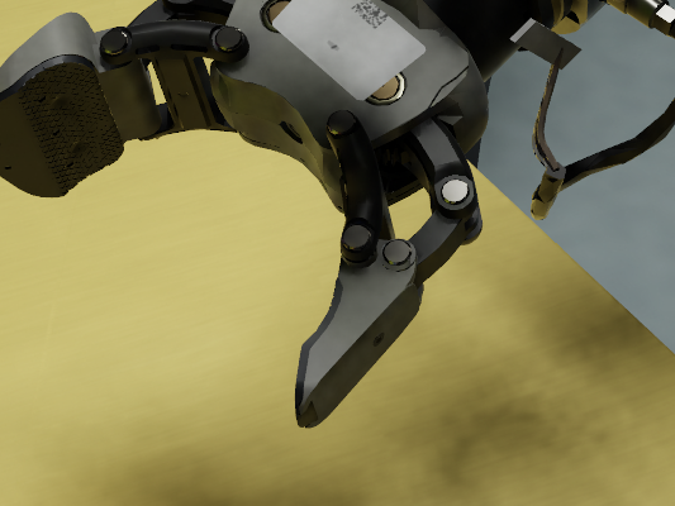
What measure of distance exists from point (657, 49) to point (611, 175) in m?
0.230

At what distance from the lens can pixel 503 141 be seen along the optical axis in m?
2.440

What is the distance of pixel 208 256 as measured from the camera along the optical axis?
100.1 centimetres

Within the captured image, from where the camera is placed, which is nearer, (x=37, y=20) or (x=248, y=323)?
(x=248, y=323)

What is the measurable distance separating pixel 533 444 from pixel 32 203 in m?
0.222

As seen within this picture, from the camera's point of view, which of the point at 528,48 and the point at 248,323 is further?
the point at 248,323

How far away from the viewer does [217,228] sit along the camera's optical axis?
101.6 cm

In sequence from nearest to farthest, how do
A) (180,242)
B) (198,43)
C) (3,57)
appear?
(198,43) → (180,242) → (3,57)

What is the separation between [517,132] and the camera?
245.4 cm

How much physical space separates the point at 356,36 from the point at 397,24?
1.2 centimetres

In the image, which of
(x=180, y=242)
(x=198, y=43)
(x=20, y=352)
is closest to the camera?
(x=198, y=43)

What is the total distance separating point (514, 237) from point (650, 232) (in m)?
1.332

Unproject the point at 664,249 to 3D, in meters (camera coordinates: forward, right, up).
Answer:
(2.324, 0.284, 0.003)

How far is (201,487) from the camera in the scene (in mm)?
896

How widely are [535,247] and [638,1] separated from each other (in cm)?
27.3

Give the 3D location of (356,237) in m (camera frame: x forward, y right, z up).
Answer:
(0.718, 0.005, 0.004)

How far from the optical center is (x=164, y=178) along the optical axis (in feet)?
3.408

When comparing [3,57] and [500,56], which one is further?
[3,57]

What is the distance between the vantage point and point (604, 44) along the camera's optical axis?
8.500ft

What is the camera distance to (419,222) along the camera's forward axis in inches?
40.56

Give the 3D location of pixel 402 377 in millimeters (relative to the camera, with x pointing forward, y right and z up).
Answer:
(952, 23, -44)

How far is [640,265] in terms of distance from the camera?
2.303 m

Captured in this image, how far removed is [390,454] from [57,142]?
202mm
